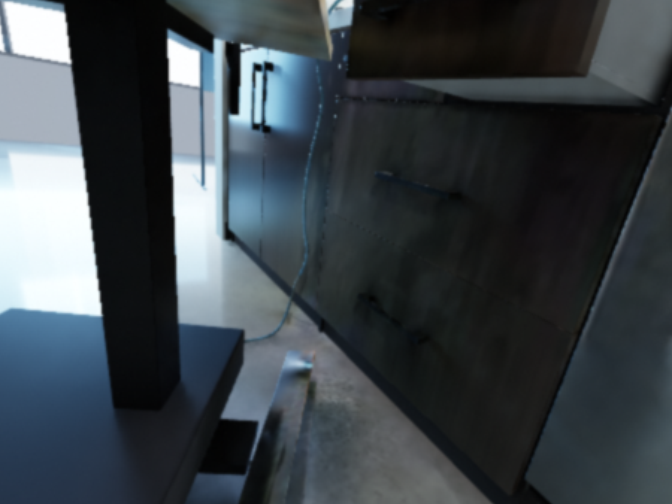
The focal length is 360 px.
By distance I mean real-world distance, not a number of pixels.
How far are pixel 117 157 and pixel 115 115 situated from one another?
4.6 cm

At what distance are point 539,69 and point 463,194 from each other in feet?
1.08

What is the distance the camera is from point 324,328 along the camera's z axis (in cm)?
117.9

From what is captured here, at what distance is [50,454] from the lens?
506 millimetres

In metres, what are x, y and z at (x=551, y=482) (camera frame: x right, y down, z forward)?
(0.330, 0.352, 0.501)

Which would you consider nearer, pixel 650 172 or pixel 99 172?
pixel 650 172

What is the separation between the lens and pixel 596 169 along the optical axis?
0.44m

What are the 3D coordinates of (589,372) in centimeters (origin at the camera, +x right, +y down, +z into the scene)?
(34.5, 16.4, 44.9)

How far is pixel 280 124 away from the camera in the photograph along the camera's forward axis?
1280 millimetres

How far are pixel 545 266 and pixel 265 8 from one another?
49.6 centimetres

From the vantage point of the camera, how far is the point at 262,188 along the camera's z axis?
4.817ft

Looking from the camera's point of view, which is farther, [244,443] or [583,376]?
[244,443]

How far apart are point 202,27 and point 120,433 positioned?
63.3 cm

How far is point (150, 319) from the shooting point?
536 mm

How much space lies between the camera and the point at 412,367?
0.78 metres

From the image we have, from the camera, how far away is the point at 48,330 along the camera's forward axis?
2.504 ft

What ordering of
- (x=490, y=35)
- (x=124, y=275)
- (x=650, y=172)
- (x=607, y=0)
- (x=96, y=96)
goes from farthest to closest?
(x=124, y=275) → (x=96, y=96) → (x=650, y=172) → (x=490, y=35) → (x=607, y=0)

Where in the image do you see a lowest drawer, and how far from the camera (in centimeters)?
(456, 376), 67.1 centimeters
